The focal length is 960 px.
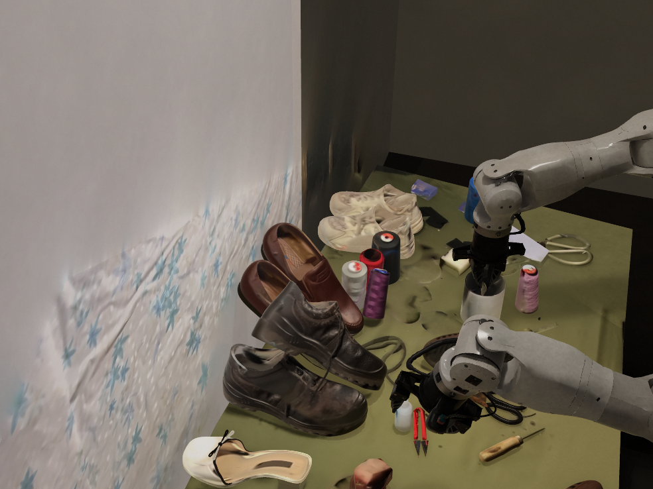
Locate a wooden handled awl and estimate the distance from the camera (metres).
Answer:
(496, 449), 1.760 metres

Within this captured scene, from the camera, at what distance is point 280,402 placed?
70.55 inches

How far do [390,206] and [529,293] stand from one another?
0.393 metres

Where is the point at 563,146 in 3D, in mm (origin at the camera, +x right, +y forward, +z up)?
(447, 1804, 185)

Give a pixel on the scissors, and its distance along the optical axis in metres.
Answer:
(588, 244), 2.228 metres

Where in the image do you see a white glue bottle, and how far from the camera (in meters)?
[404,425], 1.800 meters

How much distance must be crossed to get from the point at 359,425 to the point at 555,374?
0.526 metres

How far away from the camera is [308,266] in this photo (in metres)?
2.034

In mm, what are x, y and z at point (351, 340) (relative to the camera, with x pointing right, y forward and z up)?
(47, 1824, -183)

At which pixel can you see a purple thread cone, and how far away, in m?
(379, 277), 1.999 m

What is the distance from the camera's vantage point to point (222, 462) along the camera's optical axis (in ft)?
5.727

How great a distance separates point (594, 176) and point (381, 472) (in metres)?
0.680

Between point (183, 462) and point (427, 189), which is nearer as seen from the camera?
point (183, 462)

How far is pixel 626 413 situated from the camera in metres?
1.388

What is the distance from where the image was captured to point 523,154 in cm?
181.1

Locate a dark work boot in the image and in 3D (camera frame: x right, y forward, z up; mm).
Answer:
(327, 351), at (2, 1793, -201)

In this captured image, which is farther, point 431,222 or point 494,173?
point 431,222

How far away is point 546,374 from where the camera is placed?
4.524ft

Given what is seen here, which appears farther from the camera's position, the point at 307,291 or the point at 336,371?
the point at 307,291

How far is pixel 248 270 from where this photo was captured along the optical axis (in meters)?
1.869

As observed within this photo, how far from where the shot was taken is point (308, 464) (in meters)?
1.672

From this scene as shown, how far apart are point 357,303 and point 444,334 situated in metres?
0.220
